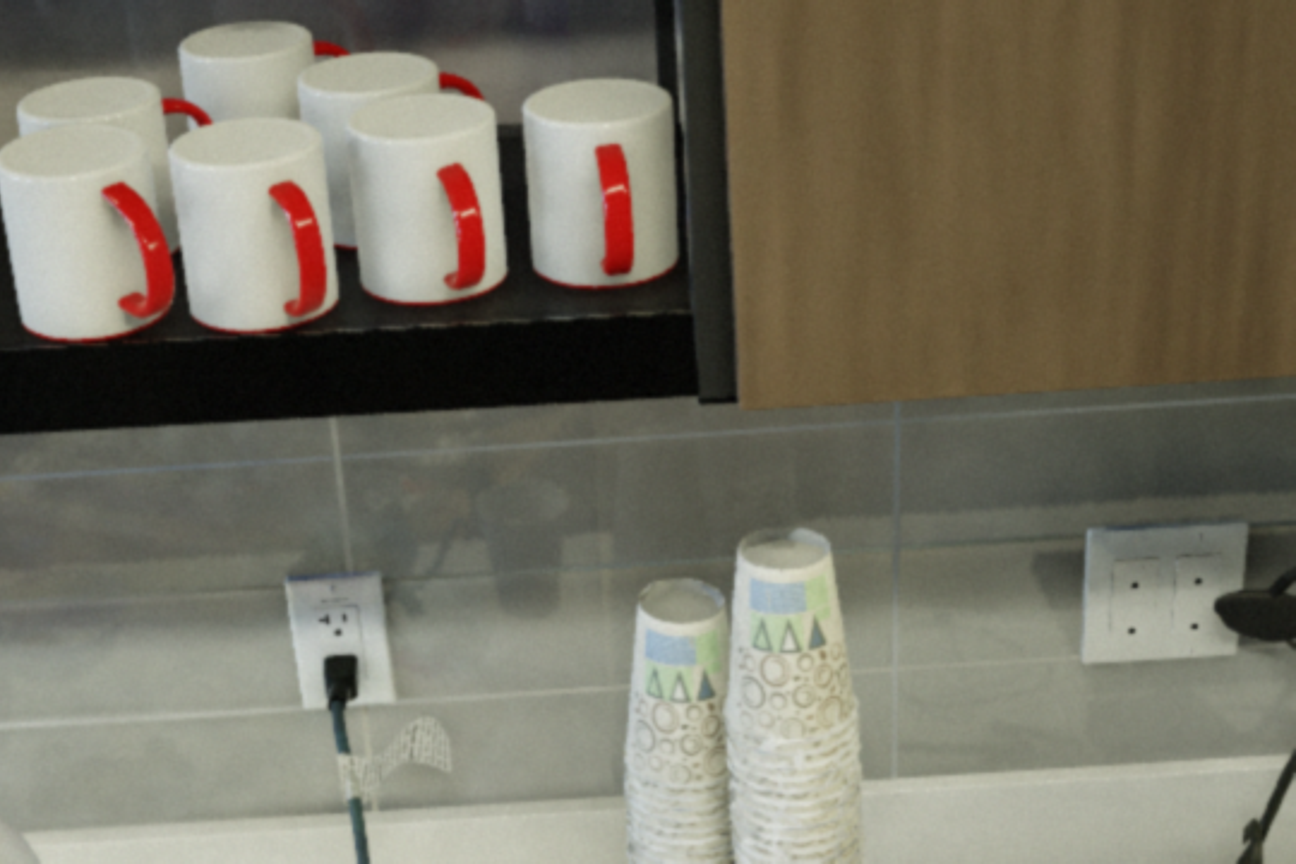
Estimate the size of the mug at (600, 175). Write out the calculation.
True span ~ 12.0 cm
Endpoints: (597, 79), (604, 287)
Span in the image = sqrt((604 - 597)**2 + (287 - 79)**2) = 208 px
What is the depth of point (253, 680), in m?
1.674
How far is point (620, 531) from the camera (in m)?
1.620
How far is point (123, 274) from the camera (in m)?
1.195
